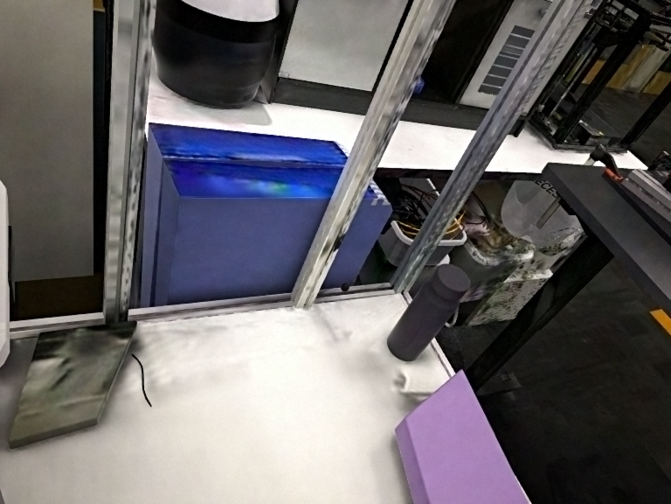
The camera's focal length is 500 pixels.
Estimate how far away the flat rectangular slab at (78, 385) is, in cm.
74.4
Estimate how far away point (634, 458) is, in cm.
207.2
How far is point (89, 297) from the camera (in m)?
1.777
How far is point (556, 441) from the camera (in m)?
2.004
